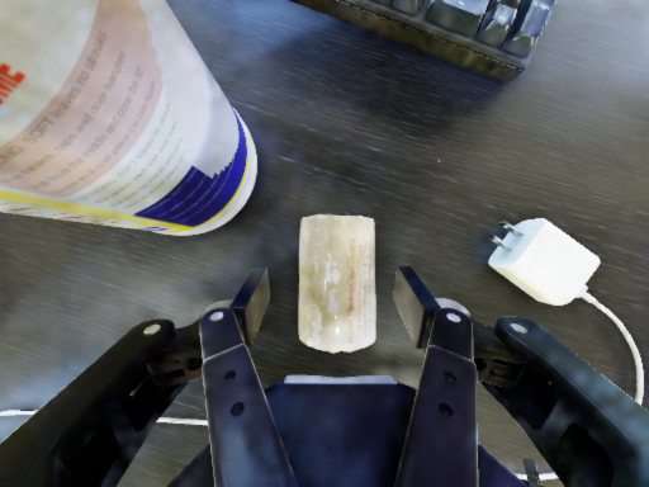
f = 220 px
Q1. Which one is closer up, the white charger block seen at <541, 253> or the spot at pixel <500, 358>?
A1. The spot at pixel <500, 358>

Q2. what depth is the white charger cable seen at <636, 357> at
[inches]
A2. Approximately 6.1 inches

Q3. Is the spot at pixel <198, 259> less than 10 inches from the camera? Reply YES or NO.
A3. YES

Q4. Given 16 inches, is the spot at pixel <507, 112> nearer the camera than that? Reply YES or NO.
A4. YES

